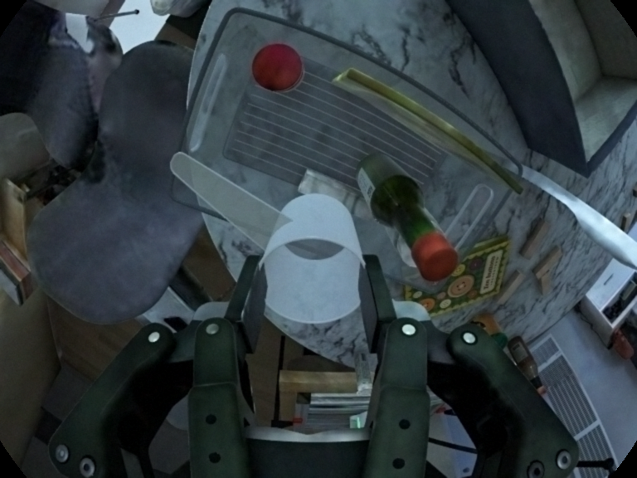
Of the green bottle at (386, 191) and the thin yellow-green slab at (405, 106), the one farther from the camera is the green bottle.
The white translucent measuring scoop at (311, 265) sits 15.4 cm from the camera.
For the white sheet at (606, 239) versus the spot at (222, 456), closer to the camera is the spot at (222, 456).
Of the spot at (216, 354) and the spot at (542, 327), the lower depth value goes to the spot at (216, 354).
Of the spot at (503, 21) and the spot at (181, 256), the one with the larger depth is the spot at (181, 256).
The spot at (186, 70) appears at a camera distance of 44.3 cm.
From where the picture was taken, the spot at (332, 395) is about 63.0 cm away.
